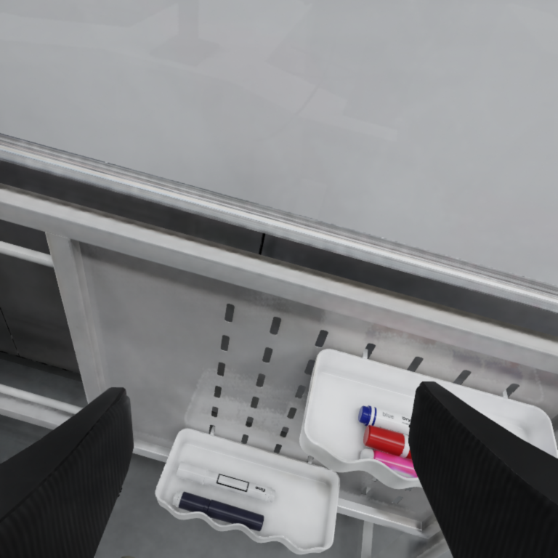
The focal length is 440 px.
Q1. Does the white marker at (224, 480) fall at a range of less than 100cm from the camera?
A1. Yes.

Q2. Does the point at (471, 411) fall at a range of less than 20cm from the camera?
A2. Yes.

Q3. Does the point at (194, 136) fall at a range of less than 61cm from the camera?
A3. Yes.

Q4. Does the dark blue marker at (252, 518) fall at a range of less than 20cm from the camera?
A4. No.

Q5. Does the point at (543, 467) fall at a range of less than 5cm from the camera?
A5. No.

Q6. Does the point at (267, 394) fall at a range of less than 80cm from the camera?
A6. Yes.

